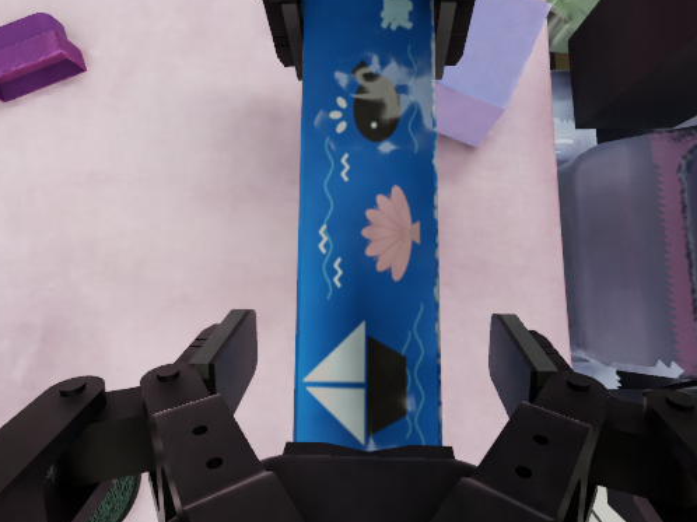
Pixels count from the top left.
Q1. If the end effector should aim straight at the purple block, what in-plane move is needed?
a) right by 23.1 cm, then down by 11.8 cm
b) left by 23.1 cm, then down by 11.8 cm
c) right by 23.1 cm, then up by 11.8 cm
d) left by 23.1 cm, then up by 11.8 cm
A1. d

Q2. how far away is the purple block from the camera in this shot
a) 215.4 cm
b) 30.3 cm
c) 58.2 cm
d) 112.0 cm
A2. b

